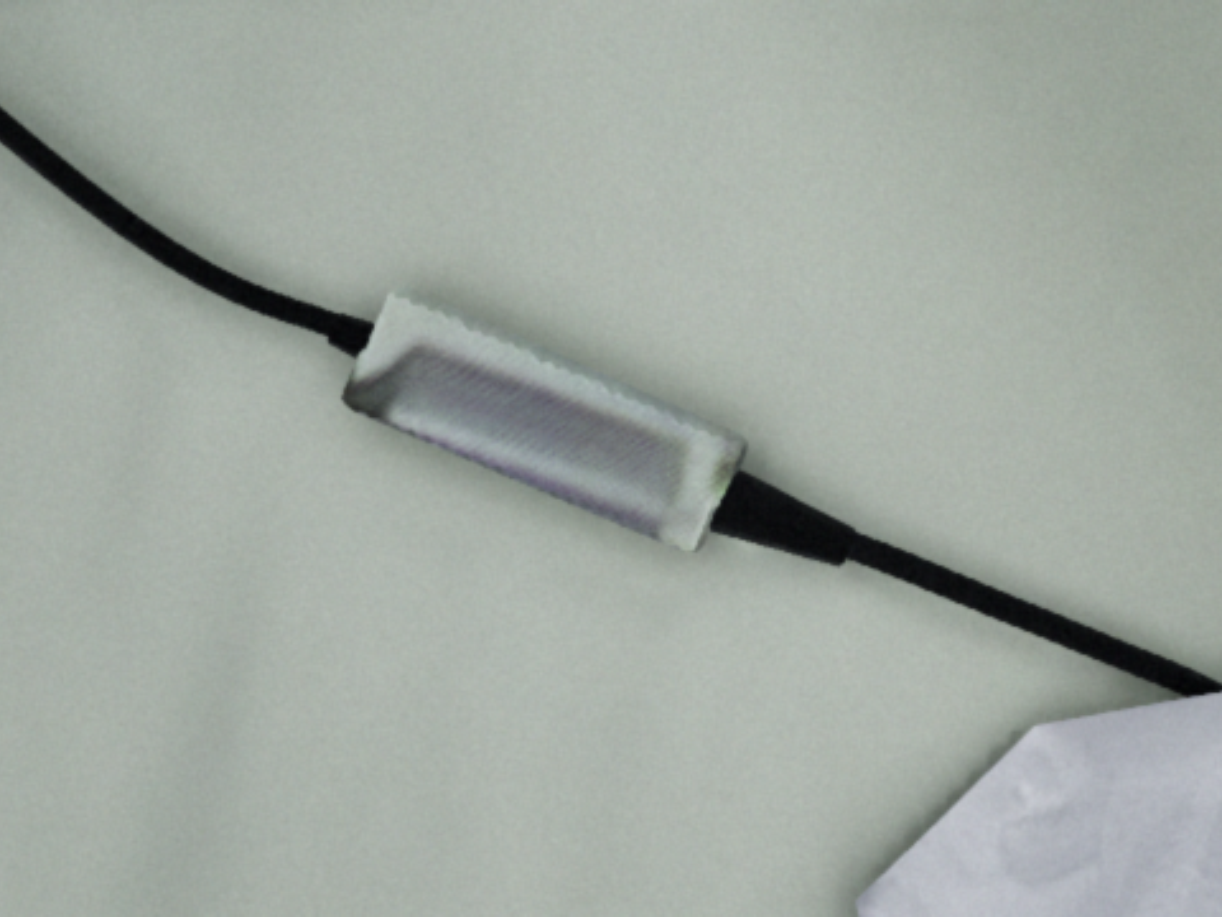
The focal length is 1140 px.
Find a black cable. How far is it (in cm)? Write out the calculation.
Pixel: (510, 388)
Edge pixels: (71, 200), (719, 503)
Size in pixels = √((719 − 71)² + (503 − 200)²) = 715 px
True size ≈ 14.1 cm
Distance = focal length × true size / size in pixels = 1140 × 14.1 / 715 = 22.5 cm
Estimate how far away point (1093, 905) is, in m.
0.236
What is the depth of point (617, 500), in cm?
23.3
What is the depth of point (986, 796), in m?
0.242
